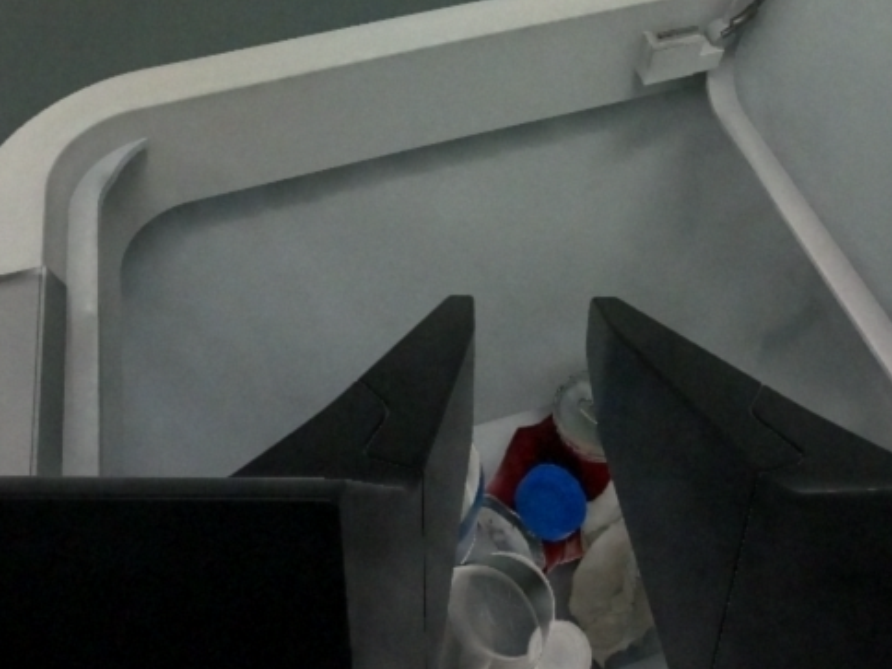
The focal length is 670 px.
### How far should the hand move laterally to line up with point column 616, row 10?
3.0 centimetres right

### Would the gripper have to move left or right to meet the blue bottle cap near column 564, row 504?
Right

### what in-plane offset gets the end effector aligned with point column 413, row 24 in the wrist cam view
2.4 centimetres left; 3.8 centimetres up

### What distance along the pointing axis separates the jaws from the blue bottle cap near column 564, row 504?
~20.4 centimetres

### Align with point column 260, row 450: left or right?
Left

### How much approach distance remains between the fingertips and point column 413, row 24?
~9.0 centimetres

### wrist camera vertical offset from the gripper's centerline to the blue bottle cap near column 564, row 504
23.8 centimetres down

